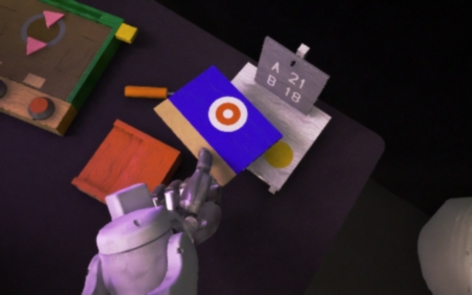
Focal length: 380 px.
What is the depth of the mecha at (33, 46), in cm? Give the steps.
Real span ≈ 3.2 cm
Edges: (26, 46), (44, 48)
Span in the image = sqrt((44 - 26)^2 + (48 - 46)^2) = 18 px
Distance = focal length * real span / span in the image = 380 * 3.2 / 18 = 67.6 cm
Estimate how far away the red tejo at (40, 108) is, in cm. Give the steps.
Real span ≈ 4.4 cm
Edges: (32, 117), (50, 99)
Span in the image = sqrt((50 - 32)^2 + (117 - 99)^2) = 25 px
Distance = focal length * real span / span in the image = 380 * 4.4 / 25 = 66.9 cm
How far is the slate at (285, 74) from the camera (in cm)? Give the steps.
Real span ≈ 11.6 cm
Edges: (260, 58), (318, 96)
Span in the image = sqrt((318 - 260)^2 + (96 - 58)^2) = 69 px
Distance = focal length * real span / span in the image = 380 * 11.6 / 69 = 63.9 cm
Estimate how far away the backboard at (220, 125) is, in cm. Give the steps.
Real span ≈ 17.1 cm
Edges: (185, 85), (253, 162)
Span in the image = sqrt((253 - 185)^2 + (162 - 85)^2) = 103 px
Distance = focal length * real span / span in the image = 380 * 17.1 / 103 = 63.1 cm
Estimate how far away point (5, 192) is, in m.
0.642
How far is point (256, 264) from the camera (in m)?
0.628
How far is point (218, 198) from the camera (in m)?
0.568
